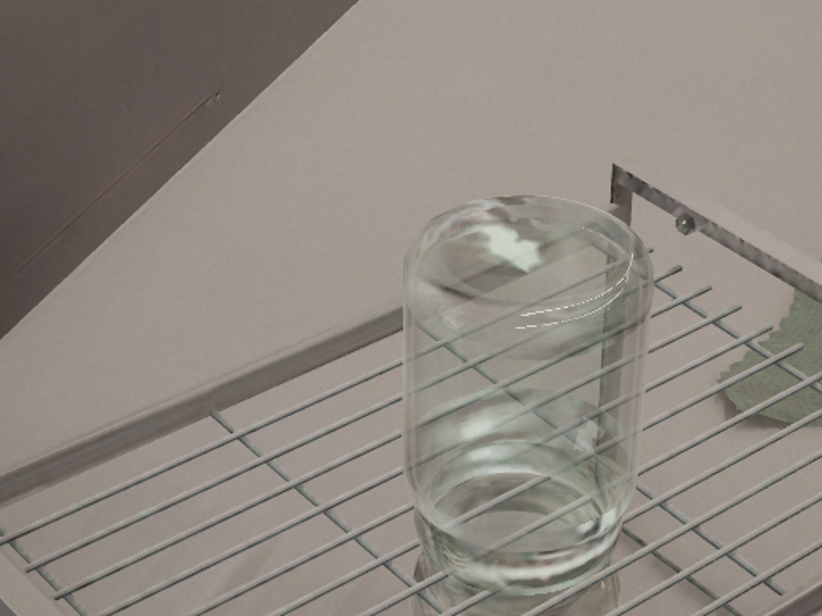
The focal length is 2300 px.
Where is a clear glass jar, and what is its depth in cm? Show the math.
Location: (481, 485)
Opposite edges: (525, 595), (529, 195)
Apparent size = sqrt((529 - 525)^2 + (595 - 195)^2) = 400 px
Physical size ≈ 12.8 cm
Depth = focal length * physical size / apparent size = 2300 * 12.8 / 400 = 73.6 cm
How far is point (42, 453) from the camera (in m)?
0.787
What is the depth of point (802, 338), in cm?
113.8
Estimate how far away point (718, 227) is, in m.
0.897
